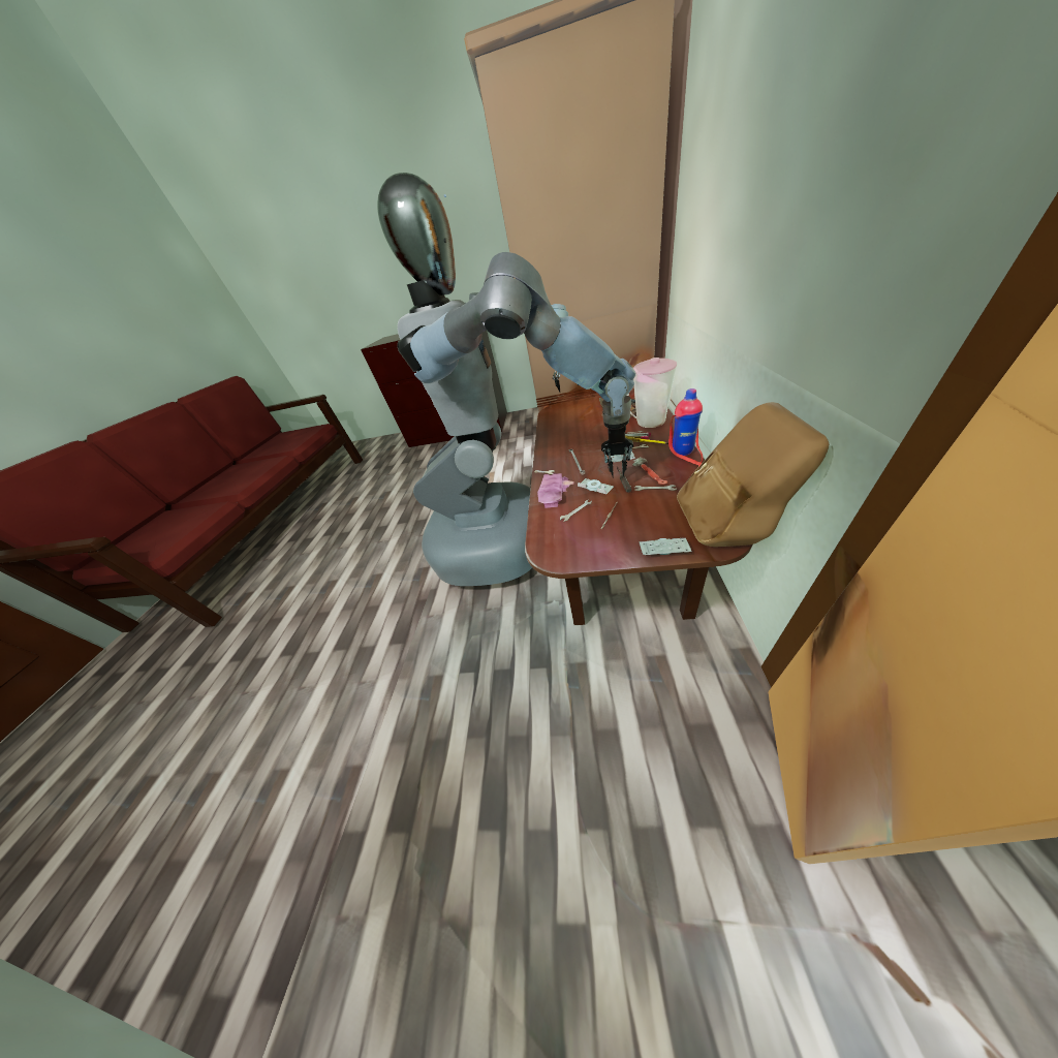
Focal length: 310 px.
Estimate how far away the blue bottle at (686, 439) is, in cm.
106.0
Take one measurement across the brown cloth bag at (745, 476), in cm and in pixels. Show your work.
Actual span ~ 23.3 cm
Edges: (710, 452), (786, 505)
Span in pixels = sqrt((786 - 710)**2 + (505 - 452)**2) = 93 px
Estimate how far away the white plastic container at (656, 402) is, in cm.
123.4
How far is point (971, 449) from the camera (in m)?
0.38
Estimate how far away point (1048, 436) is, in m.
0.30
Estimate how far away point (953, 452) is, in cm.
40.4
